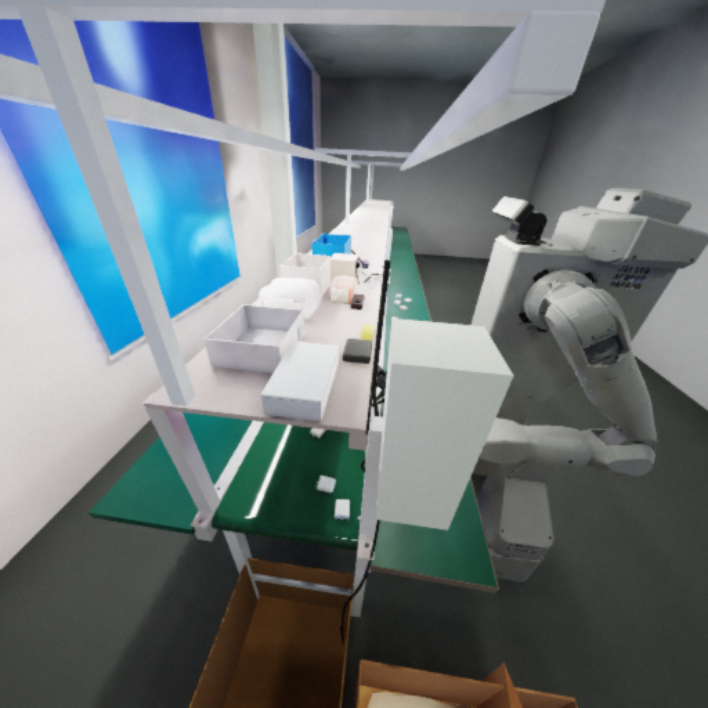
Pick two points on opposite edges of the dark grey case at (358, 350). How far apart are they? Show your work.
Real size: about 6.9 cm
Edge pixels: (344, 349), (371, 352)
Apparent size = sqrt((371 - 344)^2 + (352 - 349)^2) = 27 px
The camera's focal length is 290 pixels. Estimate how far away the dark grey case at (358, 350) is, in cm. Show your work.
Depth = focal length * real size / apparent size = 290 * 6.9 / 27 = 74.1 cm
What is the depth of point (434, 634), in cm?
115.5
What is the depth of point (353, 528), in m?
0.779
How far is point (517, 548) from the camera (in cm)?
113.3
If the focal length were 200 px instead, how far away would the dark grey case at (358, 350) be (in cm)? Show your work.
Depth = focal length * real size / apparent size = 200 * 6.9 / 27 = 51.1 cm
